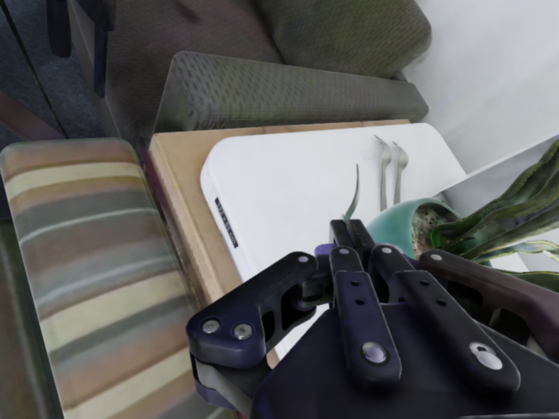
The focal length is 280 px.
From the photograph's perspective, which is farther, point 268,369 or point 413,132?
point 413,132

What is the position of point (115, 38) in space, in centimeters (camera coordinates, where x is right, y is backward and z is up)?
(-34.8, -59.8, 36.3)

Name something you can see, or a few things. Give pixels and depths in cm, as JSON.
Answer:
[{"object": "silver fork", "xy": [403, 159], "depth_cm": 47.4}, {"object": "silver spoon", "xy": [346, 217], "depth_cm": 19.4}]

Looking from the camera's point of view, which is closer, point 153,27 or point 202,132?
point 202,132

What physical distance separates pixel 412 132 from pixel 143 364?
1.959ft

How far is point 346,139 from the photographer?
443 mm

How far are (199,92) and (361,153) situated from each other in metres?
0.26

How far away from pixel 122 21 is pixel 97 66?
1.117ft

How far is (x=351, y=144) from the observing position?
444 mm

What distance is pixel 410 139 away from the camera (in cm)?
56.6

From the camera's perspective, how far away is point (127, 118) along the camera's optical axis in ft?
1.85

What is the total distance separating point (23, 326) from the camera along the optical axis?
34.1 cm

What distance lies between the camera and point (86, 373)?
0.21 metres

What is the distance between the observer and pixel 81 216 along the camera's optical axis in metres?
0.26

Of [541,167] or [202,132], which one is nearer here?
[541,167]

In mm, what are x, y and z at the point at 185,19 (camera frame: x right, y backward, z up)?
(-239, -722, 487)

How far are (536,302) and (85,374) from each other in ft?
0.91

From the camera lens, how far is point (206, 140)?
34.9 cm
